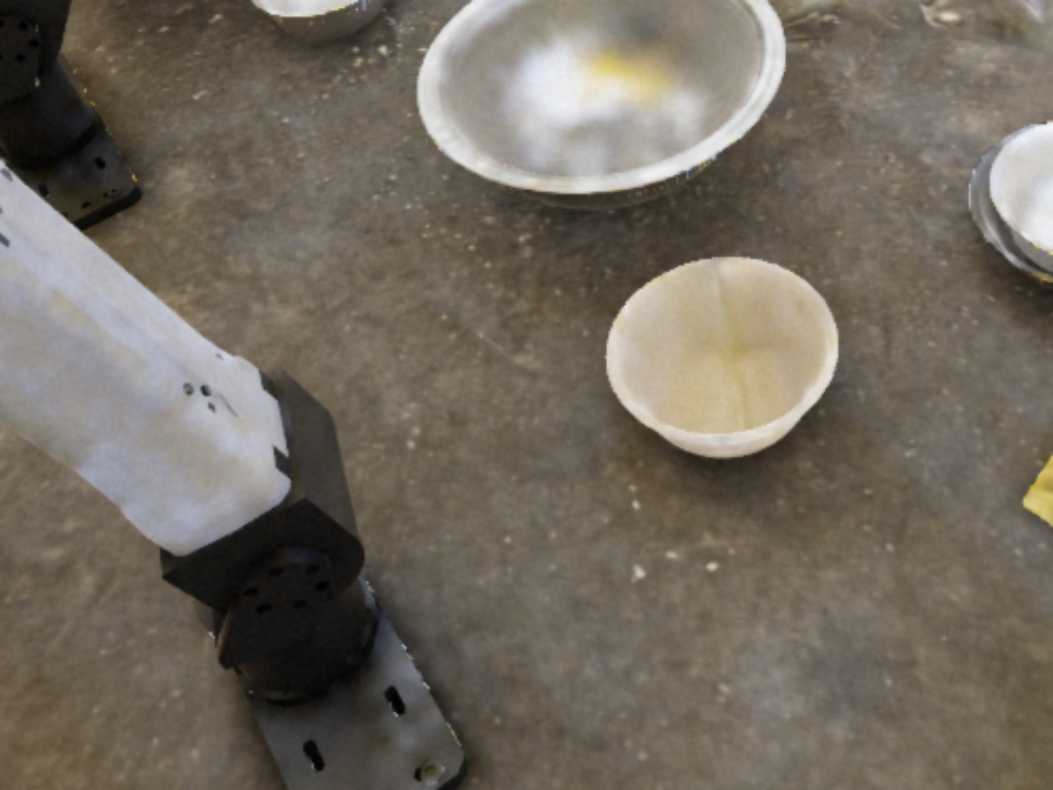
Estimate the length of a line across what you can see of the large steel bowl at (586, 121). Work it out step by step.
True size ~ 21.8 cm
Edge pixels: (419, 81), (780, 81)
Size in the image = 780 - 419 = 361 px
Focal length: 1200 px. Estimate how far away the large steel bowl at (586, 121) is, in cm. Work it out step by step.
Distance = focal length * true size / size in the image = 1200 * 21.8 / 361 = 72.5 cm
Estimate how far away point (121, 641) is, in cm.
58.2
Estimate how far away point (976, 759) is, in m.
0.492
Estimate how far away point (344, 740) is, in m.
0.523
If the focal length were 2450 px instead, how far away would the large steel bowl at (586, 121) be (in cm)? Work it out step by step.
Distance = focal length * true size / size in the image = 2450 * 21.8 / 361 = 148.0 cm
